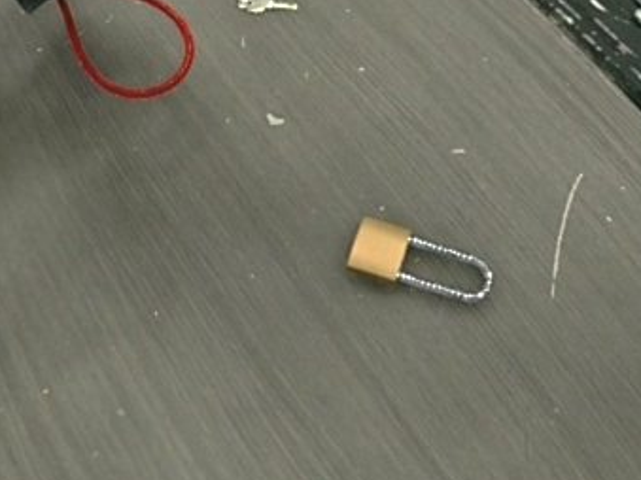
Question: Please tell me the depth of the brass padlock at column 369, row 261 as seen from the camera. In millimetres, please.
Answer: About 358 mm.

Question: Estimate how far from the lens the red cable lock at column 186, row 38 is. In millimetres, please.
Answer: About 374 mm.

Question: What distance is the point at column 526, row 131 from the camera at? In millimetres, please.
Answer: About 405 mm.

Question: Measure the straight-line distance from the point at column 392, row 118 to the red cable lock at column 186, row 38. In millimetres, please.
Answer: About 125 mm.

Question: For this image, determine the depth of the point at column 27, row 110. In millimetres, please.
Answer: About 418 mm.

Question: what is distance of the point at column 509, row 206 to the camera
In millimetres, please.
Answer: About 384 mm.

